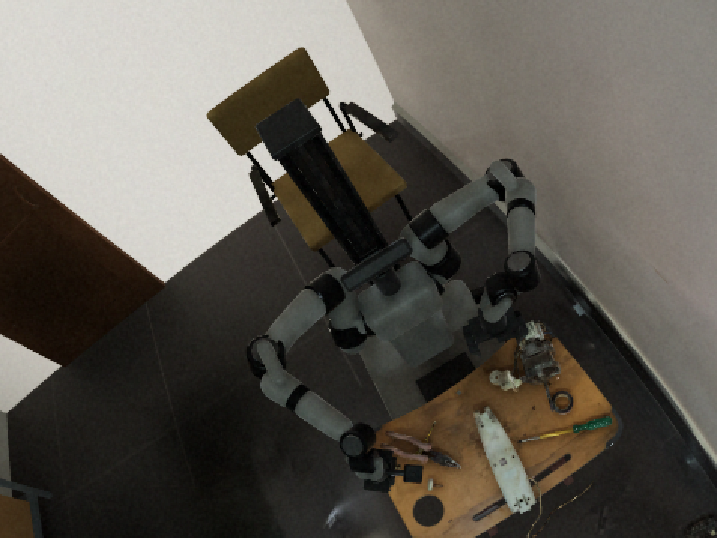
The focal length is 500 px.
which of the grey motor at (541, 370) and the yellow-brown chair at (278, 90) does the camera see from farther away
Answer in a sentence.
In this photo, of the grey motor at (541, 370) and the yellow-brown chair at (278, 90), the more distant one is the yellow-brown chair.

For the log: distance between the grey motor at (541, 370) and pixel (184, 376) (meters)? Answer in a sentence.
A straight line from the grey motor at (541, 370) to pixel (184, 376) would be 1.77 metres long.

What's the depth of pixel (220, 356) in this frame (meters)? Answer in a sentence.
The distance from the camera to pixel (220, 356) is 2.28 metres.

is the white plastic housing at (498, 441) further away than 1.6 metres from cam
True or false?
false

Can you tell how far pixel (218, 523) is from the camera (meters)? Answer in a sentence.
From where the picture was taken, pixel (218, 523) is about 1.83 metres away.

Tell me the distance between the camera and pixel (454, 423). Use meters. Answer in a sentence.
The camera depth at pixel (454, 423) is 1.23 metres.

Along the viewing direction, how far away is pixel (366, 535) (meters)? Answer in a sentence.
Pixel (366, 535) lies at roughly 1.62 metres from the camera.

